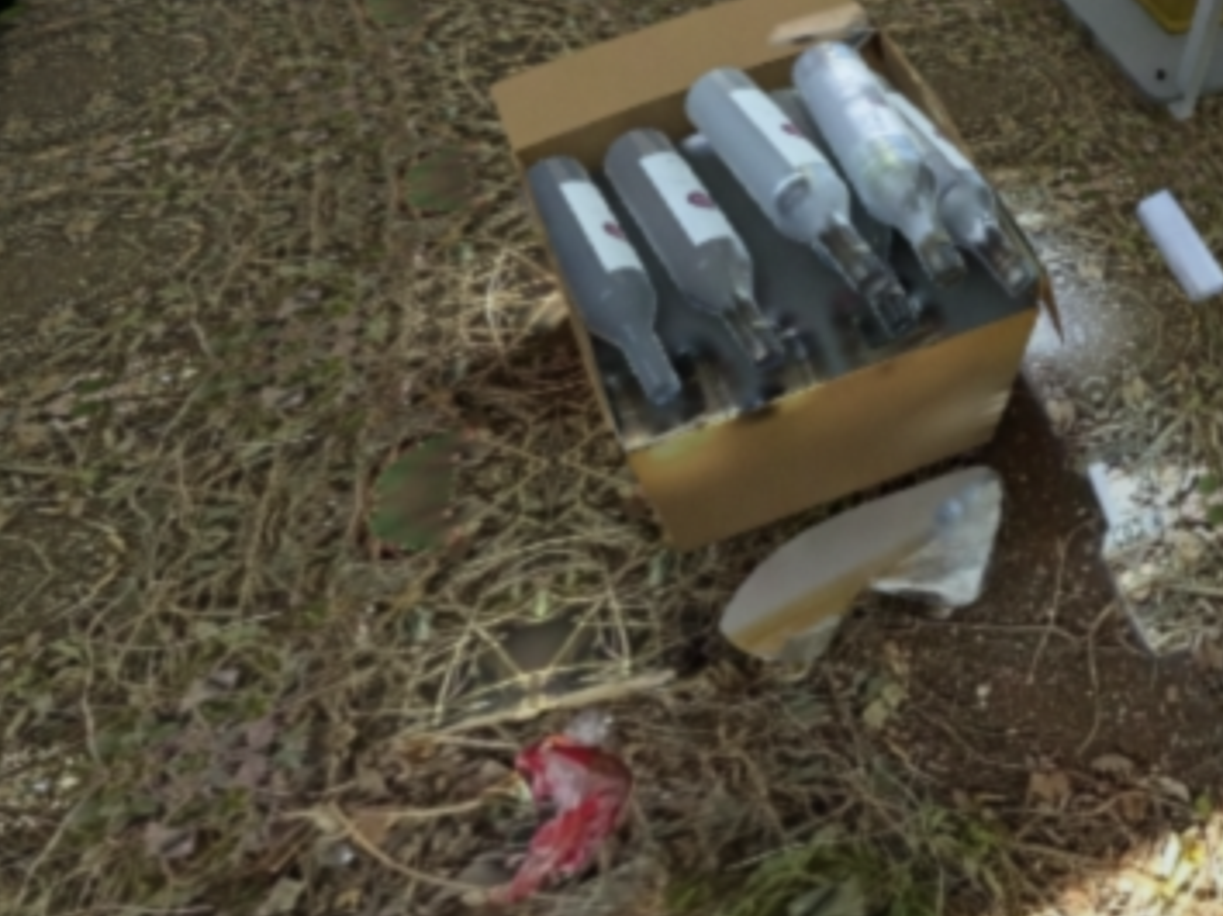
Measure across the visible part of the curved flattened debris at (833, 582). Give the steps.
True span ≈ 36.2 cm
Endpoints: (718, 625), (1008, 519)
Span in pixels = √((1008 − 718)² + (625 − 519)²) = 309 px
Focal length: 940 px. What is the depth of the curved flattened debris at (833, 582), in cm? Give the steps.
Distance = focal length × true span ÷ span in pixels = 940 × 36.2 ÷ 309 = 110.1 cm
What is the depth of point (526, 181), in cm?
88.6
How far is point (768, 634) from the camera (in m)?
1.048
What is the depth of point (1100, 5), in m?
1.246
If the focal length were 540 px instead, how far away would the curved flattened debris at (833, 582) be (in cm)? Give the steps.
Distance = focal length × true span ÷ span in pixels = 540 × 36.2 ÷ 309 = 63.3 cm
